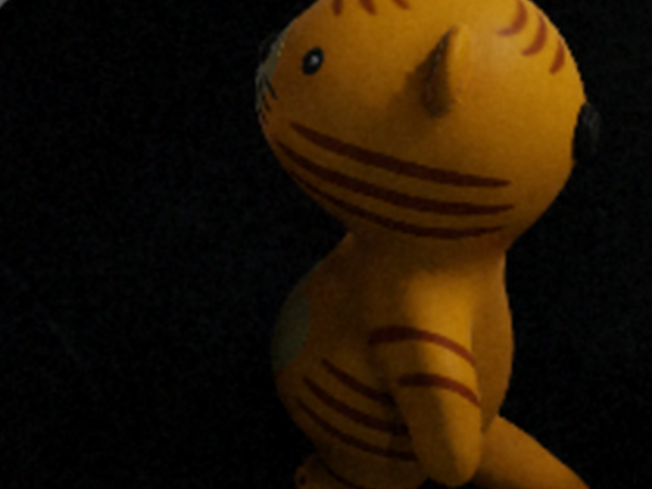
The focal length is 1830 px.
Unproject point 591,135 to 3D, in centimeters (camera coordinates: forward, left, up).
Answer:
(38.4, -5.6, 2.3)

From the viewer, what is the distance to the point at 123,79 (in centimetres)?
55.4

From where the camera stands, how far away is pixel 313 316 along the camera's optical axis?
42.6 centimetres

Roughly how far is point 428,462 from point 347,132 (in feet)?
0.249

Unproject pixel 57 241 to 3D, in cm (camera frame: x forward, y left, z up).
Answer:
(49.7, 7.2, 0.1)

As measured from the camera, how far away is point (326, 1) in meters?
0.386

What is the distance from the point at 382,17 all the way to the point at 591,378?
0.161 metres

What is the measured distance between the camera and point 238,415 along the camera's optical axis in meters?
0.463

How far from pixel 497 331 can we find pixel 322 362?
41 mm

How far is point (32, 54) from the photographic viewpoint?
1.820 feet

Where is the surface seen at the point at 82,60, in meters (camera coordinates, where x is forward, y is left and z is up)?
(0.557, 0.073, 0.055)

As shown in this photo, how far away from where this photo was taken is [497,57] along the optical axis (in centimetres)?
37.0

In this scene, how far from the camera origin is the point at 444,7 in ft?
1.222

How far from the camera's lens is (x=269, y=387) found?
47.2 cm

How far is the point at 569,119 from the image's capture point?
0.381m

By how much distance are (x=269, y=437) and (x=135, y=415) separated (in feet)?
0.111
